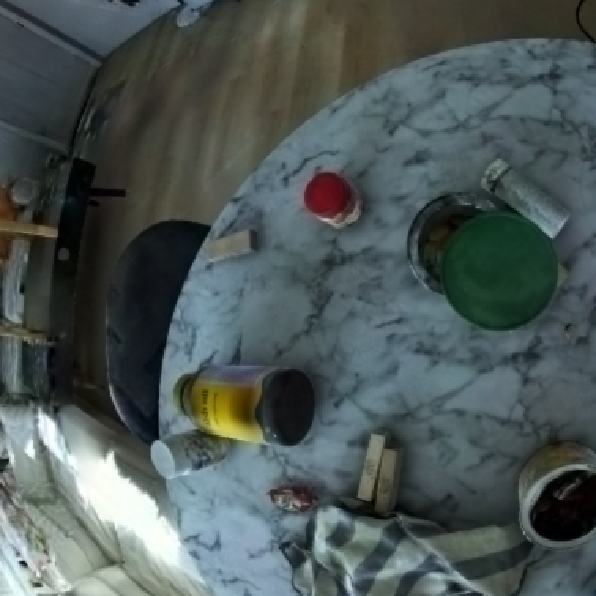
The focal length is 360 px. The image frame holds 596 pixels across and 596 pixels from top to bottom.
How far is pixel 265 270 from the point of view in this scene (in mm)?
428

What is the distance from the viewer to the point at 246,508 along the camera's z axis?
0.423 m

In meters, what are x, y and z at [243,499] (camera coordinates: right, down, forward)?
(-0.080, 0.264, 0.426)

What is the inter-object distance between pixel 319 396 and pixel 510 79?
40.8cm

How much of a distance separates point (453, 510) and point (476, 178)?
13.17 inches

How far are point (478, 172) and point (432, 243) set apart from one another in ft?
0.296

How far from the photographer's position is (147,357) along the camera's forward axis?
1.764 ft

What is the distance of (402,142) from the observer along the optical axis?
351 millimetres

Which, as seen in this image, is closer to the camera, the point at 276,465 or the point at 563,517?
the point at 563,517

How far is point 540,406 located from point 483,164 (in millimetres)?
241

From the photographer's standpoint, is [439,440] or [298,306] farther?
[298,306]

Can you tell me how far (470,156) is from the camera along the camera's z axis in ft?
1.023

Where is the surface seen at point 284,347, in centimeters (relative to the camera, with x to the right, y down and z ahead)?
(-1.6, 5.6, 40.6)

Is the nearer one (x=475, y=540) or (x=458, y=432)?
(x=475, y=540)

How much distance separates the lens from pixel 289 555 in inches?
14.68

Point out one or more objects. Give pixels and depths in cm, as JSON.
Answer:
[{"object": "crumpled striped cloth", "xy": [467, 585], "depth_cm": 22.6}, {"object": "yellow cylindrical container", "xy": [249, 413], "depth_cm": 32.6}, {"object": "green lid", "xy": [494, 295], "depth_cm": 23.4}]

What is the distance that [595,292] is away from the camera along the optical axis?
0.243 m

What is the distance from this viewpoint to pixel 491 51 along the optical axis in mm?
300
